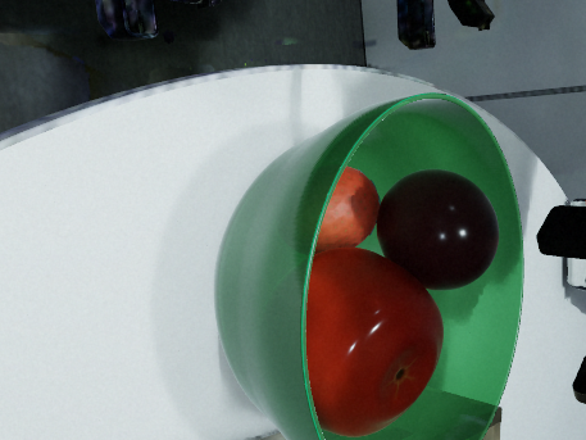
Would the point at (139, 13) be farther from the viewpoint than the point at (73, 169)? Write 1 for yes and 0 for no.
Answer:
1
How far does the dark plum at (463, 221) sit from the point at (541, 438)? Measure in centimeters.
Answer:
36.3
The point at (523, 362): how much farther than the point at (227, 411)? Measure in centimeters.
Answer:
22.0
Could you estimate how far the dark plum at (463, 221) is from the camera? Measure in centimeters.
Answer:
24.7
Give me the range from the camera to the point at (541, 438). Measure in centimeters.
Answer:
52.5
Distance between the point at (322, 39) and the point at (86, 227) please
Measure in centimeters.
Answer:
124.3
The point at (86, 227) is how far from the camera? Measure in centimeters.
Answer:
22.1
